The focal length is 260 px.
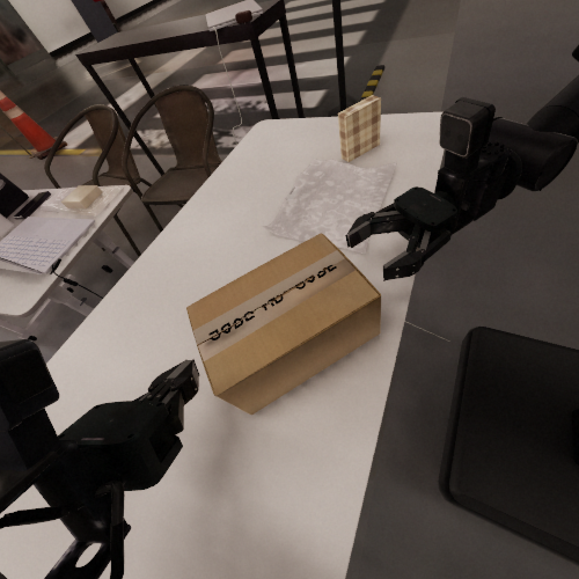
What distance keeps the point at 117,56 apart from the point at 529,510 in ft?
8.325

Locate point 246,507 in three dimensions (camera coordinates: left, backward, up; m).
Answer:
(0.046, -0.306, -0.260)

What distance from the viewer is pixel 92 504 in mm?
194

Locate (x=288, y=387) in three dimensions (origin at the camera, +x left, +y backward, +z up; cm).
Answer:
(-0.5, -35.8, -13.7)

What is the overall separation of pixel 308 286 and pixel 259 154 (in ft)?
1.994

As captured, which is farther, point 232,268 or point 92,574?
point 232,268

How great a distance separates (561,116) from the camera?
0.349 m

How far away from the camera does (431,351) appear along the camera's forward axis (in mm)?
1095

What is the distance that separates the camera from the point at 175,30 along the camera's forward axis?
1428mm

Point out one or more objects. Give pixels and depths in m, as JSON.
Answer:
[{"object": "chair", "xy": [190, 101], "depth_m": 1.570}, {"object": "laptop", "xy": [19, 250], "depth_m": 1.005}, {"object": "beige plaid box", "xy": [364, 123], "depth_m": 0.605}, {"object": "brown cardboard carton", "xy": [266, 327], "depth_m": 0.319}]

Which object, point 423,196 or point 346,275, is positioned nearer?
point 346,275

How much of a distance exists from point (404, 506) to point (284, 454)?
2.751 ft

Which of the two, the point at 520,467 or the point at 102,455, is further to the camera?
the point at 520,467

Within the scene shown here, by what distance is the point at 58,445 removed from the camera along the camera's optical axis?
0.601ft

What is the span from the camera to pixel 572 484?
0.595m

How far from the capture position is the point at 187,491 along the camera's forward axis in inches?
13.16

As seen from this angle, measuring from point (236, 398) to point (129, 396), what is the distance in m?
0.233

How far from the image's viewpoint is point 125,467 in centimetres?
21.8
